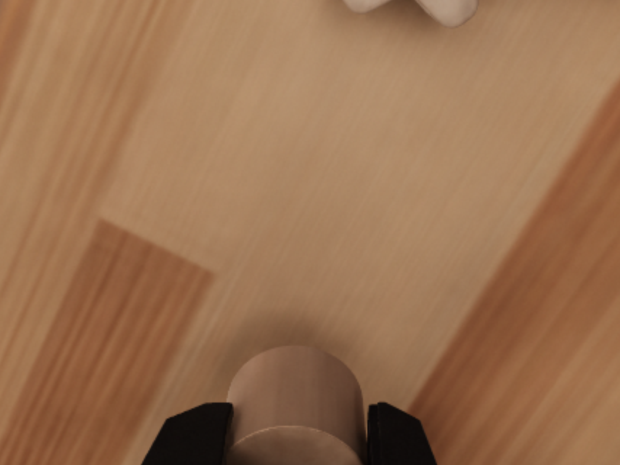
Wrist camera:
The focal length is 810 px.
Estimate how far from the lens point (x=415, y=342) is. Measure in cm. 19.7 cm
Estimate how far from the lens point (x=214, y=114) is. Measure in cm. 17.9 cm
Estimate how far from the lens point (x=22, y=292) is. Measure in cm. 19.5 cm
